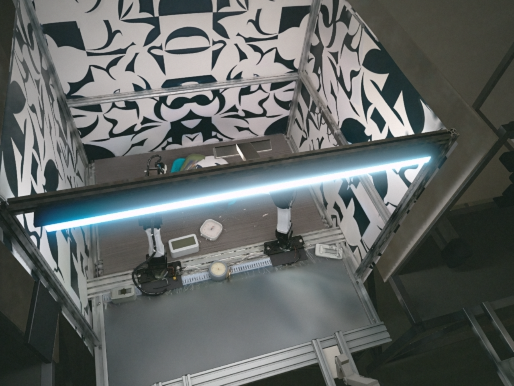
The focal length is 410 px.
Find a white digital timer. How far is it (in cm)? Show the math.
Location: (182, 242)
Endpoints: (169, 249), (197, 242)
Span in pixels = sqrt((197 - 169)^2 + (249 - 242)^2) = 29 px
Actual span: about 13.4 cm
Distance from the camera = focal length * actual span / span in pixels = 410 * 13.4 / 29 = 189.4 cm
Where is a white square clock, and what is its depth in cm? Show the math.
Location: (213, 227)
Endpoints: (202, 224), (219, 235)
Span in pixels = sqrt((219 - 202)^2 + (235 - 224)^2) = 20 px
Actual span: about 9.9 cm
Distance from the camera = focal length * actual span / span in pixels = 410 * 9.9 / 20 = 202.9 cm
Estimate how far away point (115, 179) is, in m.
2.19
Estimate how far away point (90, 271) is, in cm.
190.9
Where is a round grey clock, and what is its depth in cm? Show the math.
Location: (216, 272)
Endpoints: (208, 271), (230, 271)
Span in pixels = 230 - 208 = 22 px
Actual span: about 10.2 cm
Distance from the camera = focal length * actual span / span in pixels = 410 * 10.2 / 22 = 190.1 cm
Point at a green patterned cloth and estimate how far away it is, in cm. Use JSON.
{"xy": [186, 165], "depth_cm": 214.3}
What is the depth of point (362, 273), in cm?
193.4
